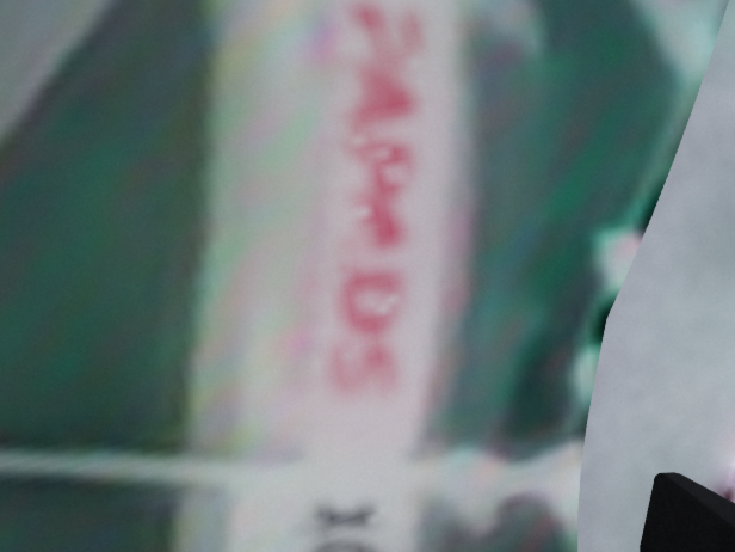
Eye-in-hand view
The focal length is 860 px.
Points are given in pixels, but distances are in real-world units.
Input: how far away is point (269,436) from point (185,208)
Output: Estimated: 2.4 cm.
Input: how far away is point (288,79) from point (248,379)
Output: Estimated: 3.0 cm.
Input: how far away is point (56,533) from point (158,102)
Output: Estimated: 4.3 cm.
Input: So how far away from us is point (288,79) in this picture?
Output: About 8.2 cm from the camera.
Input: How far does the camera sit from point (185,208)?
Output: Looks like 8.1 cm.
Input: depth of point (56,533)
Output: 8.4 cm from the camera.
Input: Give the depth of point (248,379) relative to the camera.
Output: That's 8.5 cm.
